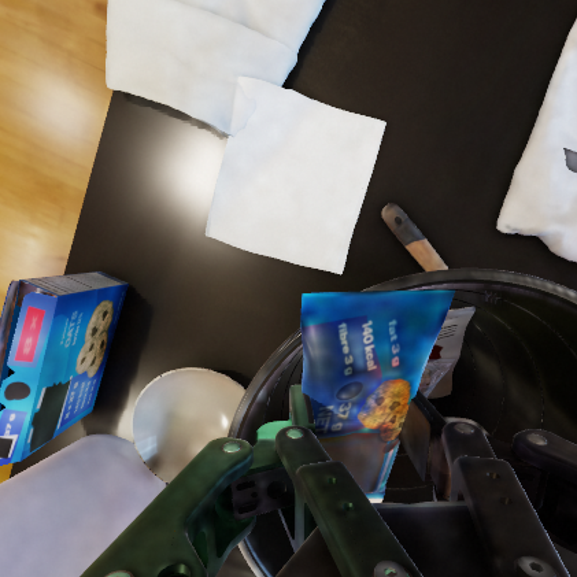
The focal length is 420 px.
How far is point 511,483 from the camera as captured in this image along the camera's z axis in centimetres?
8.8

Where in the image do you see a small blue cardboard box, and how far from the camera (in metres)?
[76,325], 0.436 metres

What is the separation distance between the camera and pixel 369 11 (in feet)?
1.606

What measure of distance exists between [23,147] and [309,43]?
3.724ft

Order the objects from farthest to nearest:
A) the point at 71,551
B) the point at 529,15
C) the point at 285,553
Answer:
1. the point at 529,15
2. the point at 71,551
3. the point at 285,553

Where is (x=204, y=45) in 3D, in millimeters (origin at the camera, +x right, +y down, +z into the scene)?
(-81, -219, 470)

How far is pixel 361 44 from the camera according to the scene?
492 millimetres

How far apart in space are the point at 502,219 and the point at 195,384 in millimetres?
400

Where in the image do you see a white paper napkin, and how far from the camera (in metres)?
[280, 182], 0.506 metres

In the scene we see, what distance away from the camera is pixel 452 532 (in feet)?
0.257

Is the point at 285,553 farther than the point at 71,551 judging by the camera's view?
No

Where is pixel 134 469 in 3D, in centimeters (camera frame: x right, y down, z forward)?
(-19.5, 24.1, 49.6)

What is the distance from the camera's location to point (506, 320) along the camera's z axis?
13.00 inches

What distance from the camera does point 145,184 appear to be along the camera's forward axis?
1.712 feet

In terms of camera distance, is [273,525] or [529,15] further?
[529,15]

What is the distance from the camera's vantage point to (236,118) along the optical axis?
1.539 feet

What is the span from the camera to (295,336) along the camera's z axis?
24.0 cm

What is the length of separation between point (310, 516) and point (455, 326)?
0.315 m

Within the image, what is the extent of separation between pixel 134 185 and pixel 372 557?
1.702ft
